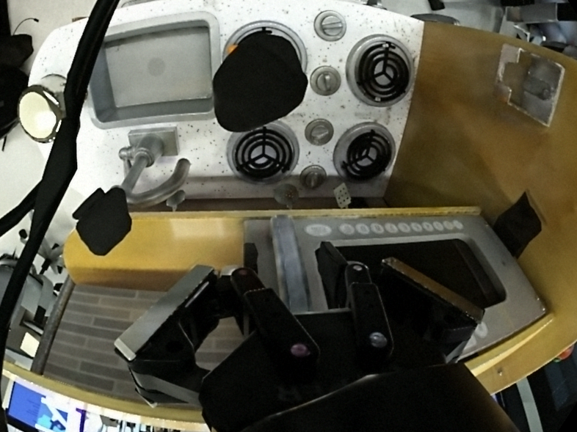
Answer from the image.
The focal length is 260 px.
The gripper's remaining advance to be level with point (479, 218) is 68 mm.
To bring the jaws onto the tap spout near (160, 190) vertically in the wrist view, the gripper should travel 16 mm up.
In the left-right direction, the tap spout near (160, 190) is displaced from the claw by 127 mm left.
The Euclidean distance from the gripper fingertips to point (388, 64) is 381 mm.
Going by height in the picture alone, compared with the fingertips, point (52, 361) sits lower.
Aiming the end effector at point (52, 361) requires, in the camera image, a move down.
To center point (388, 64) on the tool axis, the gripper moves 212 mm right and 212 mm up.
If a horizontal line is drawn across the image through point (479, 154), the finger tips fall below it.
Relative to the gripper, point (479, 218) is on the right.
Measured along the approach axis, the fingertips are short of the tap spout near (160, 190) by 139 mm.
